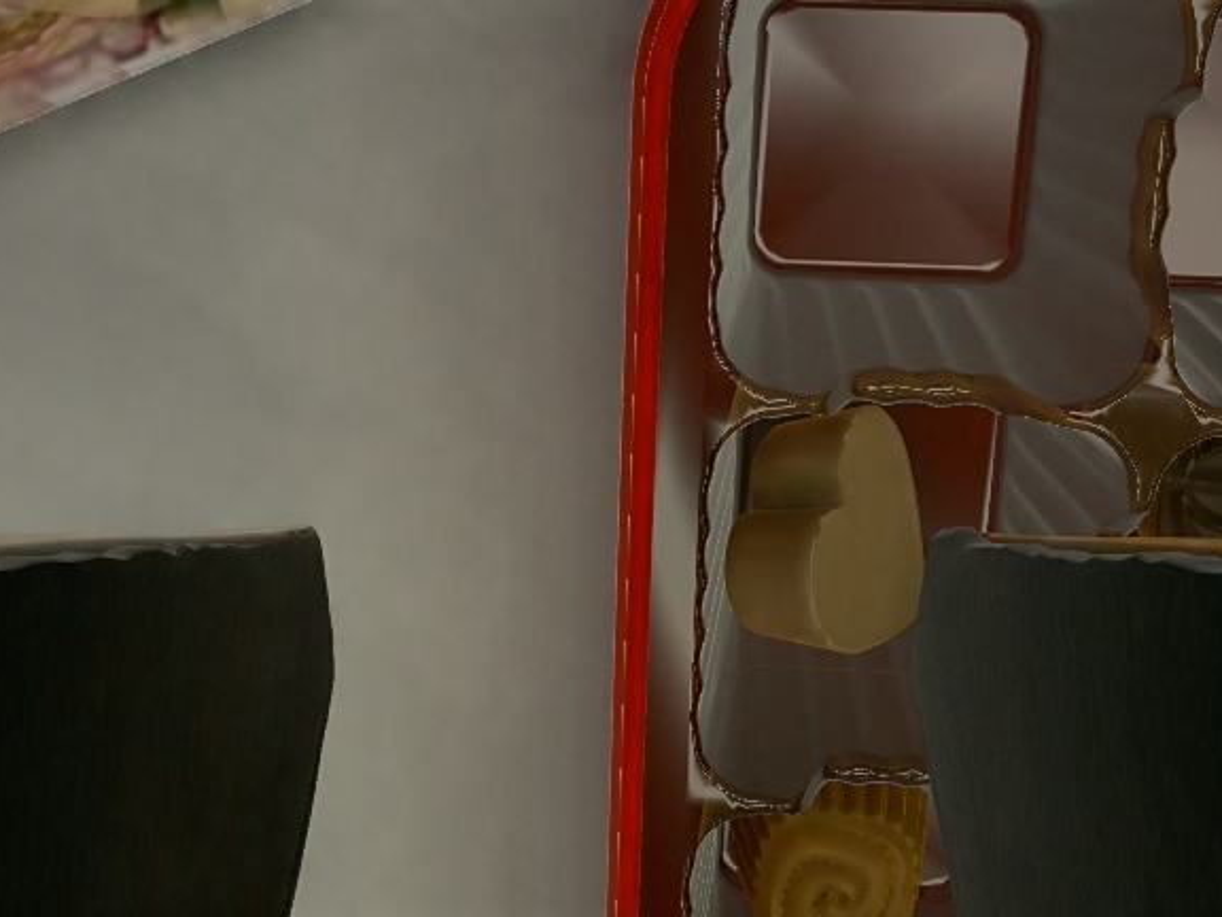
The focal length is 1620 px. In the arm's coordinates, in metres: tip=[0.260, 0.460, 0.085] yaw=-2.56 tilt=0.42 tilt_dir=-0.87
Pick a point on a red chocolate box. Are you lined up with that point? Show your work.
Red chocolate box: pixel (650, 73)
Where the gripper would land: (664, 332)
Offset right in the picture ≈ -0.001 m
Offset up in the picture ≈ 0.024 m
Picture right, in the arm's axes = (cos(yaw), sin(yaw)) = (cos(-2.56), sin(-2.56)) = (-0.836, -0.549)
Picture up, in the arm's axes = (-sin(yaw), cos(yaw)) = (0.549, -0.836)
Move = offset right × picture right + offset up × picture up = -0.001 × (-0.836, -0.549) + 0.024 × (0.549, -0.836) = (0.014, -0.020) m
New position = tip + move = (0.260, 0.460) + (0.014, -0.020) = (0.274, 0.440) m
Length of the move = √(0.014² + (-0.020)²) = 0.024 m
Lined up (within 0.02 m)? 0.024 ≥ 0.02, so no
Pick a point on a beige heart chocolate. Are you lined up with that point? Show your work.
Beige heart chocolate: pixel (819, 557)
Where the gripper would land: (664, 332)
Offset right in the picture ≈ 0.016 m
Offset up in the picture ≈ -0.030 m
Picture right, in the arm's axes = (cos(yaw), sin(yaw)) = (cos(-2.56), sin(-2.56)) = (-0.836, -0.549)
Picture up, in the arm's axes = (-sin(yaw), cos(yaw)) = (0.549, -0.836)
Move = offset right × picture right + offset up × picture up = 0.016 × (-0.836, -0.549) + (-0.030) × (0.549, -0.836) = (-0.030, 0.016) m
New position = tip + move = (0.260, 0.460) + (-0.030, 0.016) = (0.230, 0.476) m
Length of the move = √((-0.030)² + 0.016²) = 0.034 m
Lined up (within 0.02 m)? 0.034 ≥ 0.02, so no
